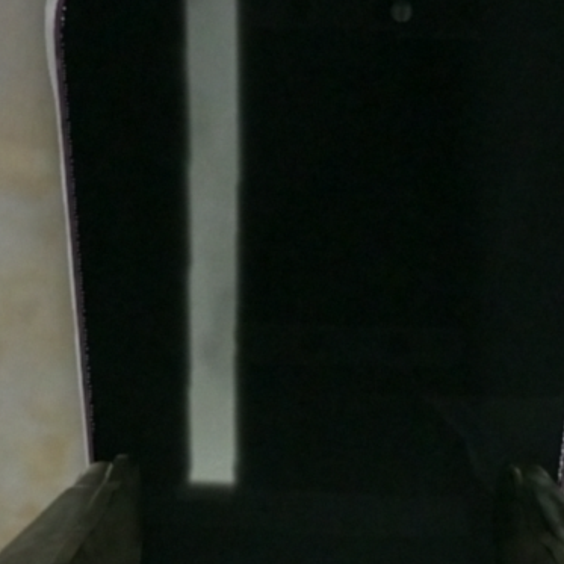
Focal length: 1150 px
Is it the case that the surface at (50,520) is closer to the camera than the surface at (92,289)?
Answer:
yes
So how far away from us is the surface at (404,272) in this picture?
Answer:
15.6cm
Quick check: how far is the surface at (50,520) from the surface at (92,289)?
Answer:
4.7cm
